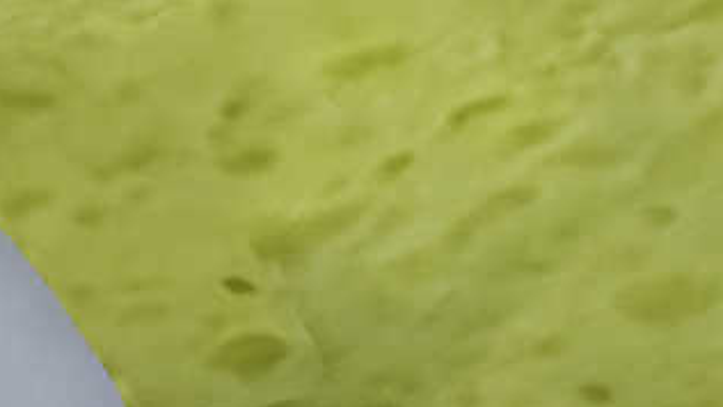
### The yellow green sponge located at column 431, row 302 — depth? I need it in centimeters. Tell me briefly.
Its depth is about 9.9 cm.

### distance camera the point at column 83, row 323
I need it in centimeters. Tell me briefly.
Estimated at 10.5 cm.

### What is the distance between the yellow green sponge located at column 431, row 302 and the point at column 387, row 195, measured point to point? I need it in centimeters. Tell me briefly.
About 1.1 cm, straight-line.

### Estimate the camera's range to the point at column 559, row 346. I need it in centimeters. Tell me briefly.
10.1 cm or so.

### the depth at the point at column 657, row 186? I need it in centimeters. Tell me briefly.
I'd say 8.9 cm.

### The point at column 387, row 195: less than 15 cm from camera? Reply YES or NO.
YES

